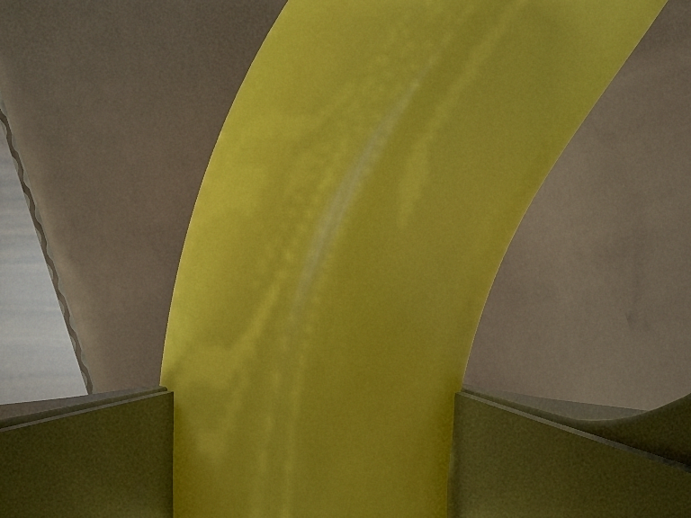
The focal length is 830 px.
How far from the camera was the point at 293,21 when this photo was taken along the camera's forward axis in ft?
0.31

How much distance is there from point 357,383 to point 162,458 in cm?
2.5

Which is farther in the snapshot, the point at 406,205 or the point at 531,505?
the point at 406,205

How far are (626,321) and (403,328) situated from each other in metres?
0.30

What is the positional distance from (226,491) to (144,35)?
4.74 inches

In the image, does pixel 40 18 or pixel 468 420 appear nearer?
pixel 468 420

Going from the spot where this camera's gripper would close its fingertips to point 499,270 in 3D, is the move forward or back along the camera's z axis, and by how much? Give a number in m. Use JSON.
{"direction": "forward", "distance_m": 0.246}

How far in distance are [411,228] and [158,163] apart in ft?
0.34

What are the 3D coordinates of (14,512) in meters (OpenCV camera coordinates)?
(-0.023, 0.017, 0.057)

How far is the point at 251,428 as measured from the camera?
9.1cm

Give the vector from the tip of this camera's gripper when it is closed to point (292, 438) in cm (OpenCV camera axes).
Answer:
(-0.1, -0.2, -3.0)

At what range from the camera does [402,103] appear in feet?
0.28

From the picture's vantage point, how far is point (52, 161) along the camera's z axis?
158 mm

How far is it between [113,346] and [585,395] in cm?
26.2

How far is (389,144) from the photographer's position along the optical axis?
85mm

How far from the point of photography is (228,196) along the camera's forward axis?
9.5cm

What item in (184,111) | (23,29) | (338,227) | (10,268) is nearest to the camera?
(338,227)

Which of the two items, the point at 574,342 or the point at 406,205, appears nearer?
the point at 406,205

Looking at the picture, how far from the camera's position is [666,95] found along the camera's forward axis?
14.41 inches

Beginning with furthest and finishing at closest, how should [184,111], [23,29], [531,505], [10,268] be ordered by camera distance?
[10,268] > [184,111] > [23,29] > [531,505]

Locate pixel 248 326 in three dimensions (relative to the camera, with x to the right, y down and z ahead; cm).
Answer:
(-1.1, 0.7, 9.1)

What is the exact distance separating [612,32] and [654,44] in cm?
30.3

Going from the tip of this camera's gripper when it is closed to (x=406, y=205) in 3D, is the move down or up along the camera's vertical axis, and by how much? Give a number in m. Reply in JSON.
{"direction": "up", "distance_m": 0.027}

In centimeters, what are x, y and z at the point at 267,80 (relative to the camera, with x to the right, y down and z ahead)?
(-0.9, -2.0, 9.4)

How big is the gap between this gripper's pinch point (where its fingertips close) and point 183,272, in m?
0.03

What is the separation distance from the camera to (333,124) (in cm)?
8.7

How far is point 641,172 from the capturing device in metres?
0.37
